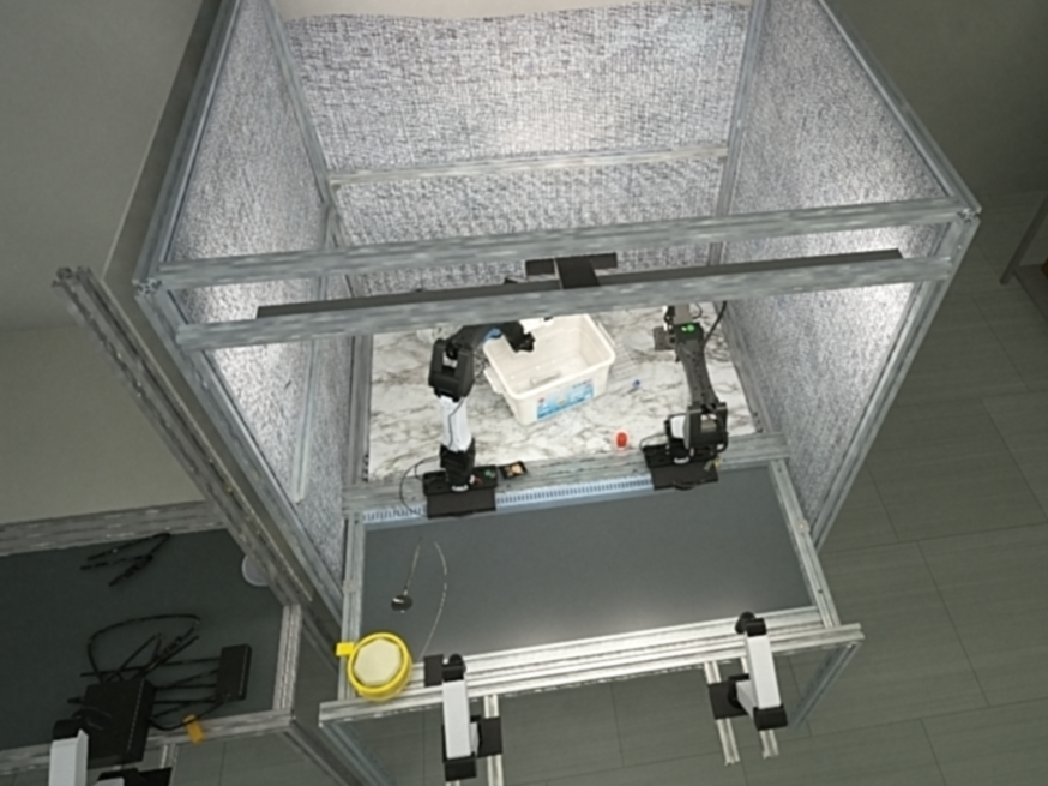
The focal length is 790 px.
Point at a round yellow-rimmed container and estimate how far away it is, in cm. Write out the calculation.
Location: (386, 675)
Opposite edges: (364, 638), (393, 697)
Apparent size = √((393 - 364)² + (697 - 638)²) = 66 px
Real size ≈ 14.6 cm
Depth = focal length × real size / apparent size = 790 × 14.6 / 66 = 174.8 cm
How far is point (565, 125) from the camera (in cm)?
226.6
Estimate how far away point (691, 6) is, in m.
2.072
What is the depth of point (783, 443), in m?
2.280
